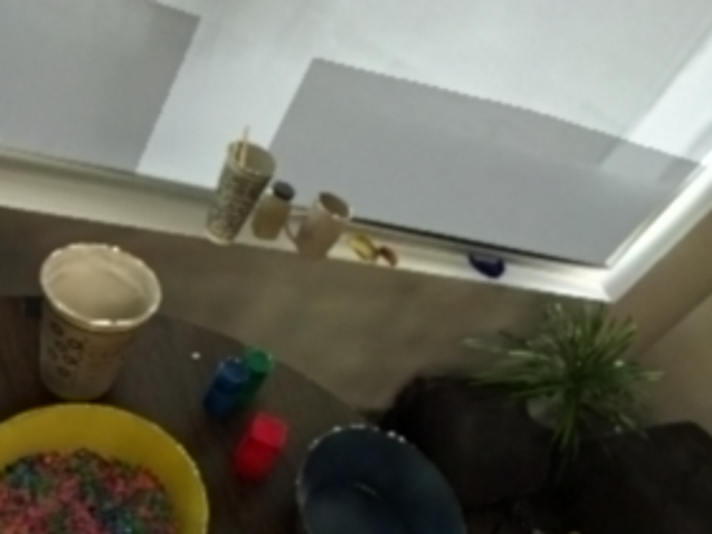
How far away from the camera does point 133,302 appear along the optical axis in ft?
1.953

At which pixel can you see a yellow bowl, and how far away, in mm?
(29, 434), 495 mm

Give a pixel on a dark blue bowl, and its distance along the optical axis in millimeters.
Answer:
(363, 504), 640 millimeters

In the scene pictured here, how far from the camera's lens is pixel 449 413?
5.234ft

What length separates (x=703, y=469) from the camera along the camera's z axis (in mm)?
1600

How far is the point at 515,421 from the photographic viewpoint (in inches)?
65.87

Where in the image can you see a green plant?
[578, 370]

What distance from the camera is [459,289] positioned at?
1508mm

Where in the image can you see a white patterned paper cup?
[112, 287]

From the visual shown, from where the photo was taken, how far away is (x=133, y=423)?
20.78 inches

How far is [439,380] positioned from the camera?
1649 mm

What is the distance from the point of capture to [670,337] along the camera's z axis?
1.986 meters
